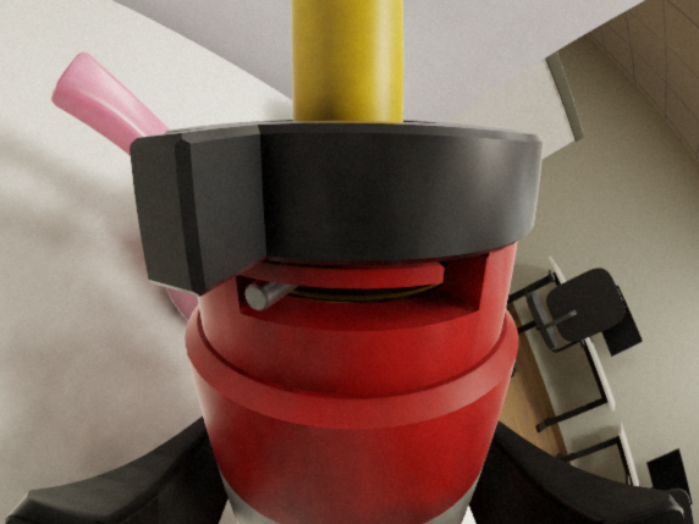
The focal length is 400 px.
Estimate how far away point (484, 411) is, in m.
0.06
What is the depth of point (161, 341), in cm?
15.7
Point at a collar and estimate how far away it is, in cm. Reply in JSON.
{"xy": [333, 204], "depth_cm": 4.2}
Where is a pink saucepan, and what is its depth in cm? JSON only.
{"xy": [98, 110], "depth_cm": 10.2}
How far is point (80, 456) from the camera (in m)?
0.11
